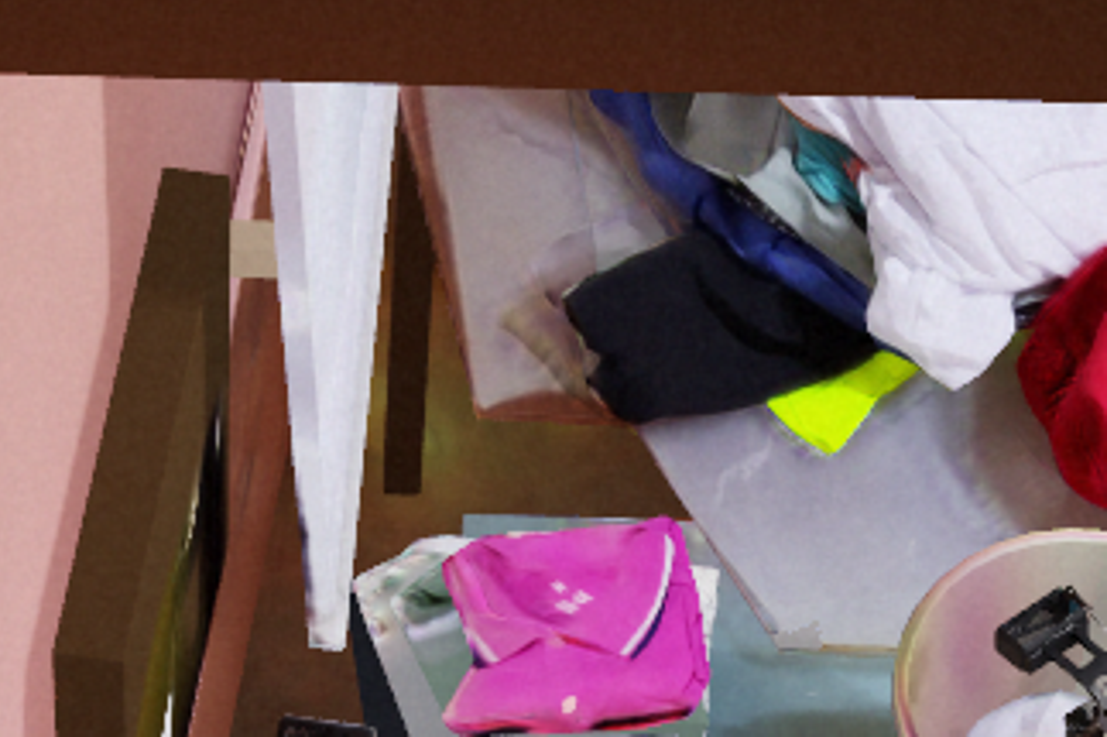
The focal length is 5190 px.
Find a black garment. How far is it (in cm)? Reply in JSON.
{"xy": [666, 306], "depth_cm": 438.1}
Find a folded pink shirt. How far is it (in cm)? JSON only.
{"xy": [532, 649], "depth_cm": 408.9}
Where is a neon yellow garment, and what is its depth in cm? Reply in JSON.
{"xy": [834, 406], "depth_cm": 435.1}
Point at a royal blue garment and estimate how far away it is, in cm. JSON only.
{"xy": [779, 262], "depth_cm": 438.4}
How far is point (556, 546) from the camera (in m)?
4.150
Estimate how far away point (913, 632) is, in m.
3.960
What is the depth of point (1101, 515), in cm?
428.7
